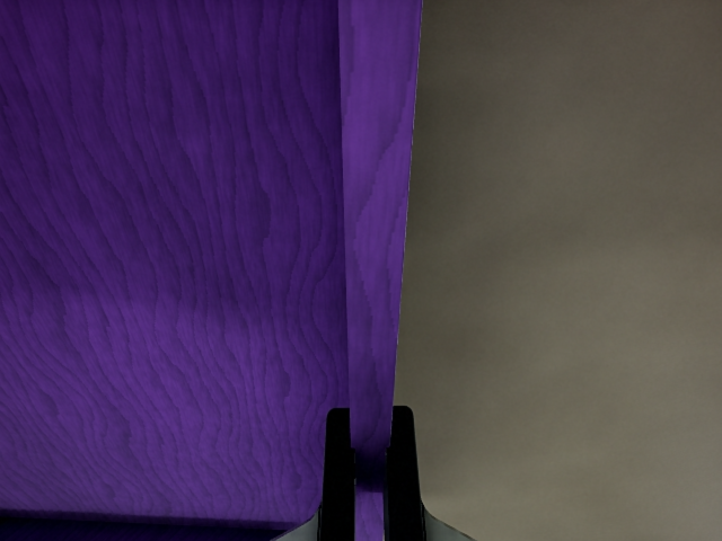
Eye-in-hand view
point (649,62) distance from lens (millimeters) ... 110
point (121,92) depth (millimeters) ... 96
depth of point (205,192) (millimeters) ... 110
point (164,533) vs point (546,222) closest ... point (546,222)
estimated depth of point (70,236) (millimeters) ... 121
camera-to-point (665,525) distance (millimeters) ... 264
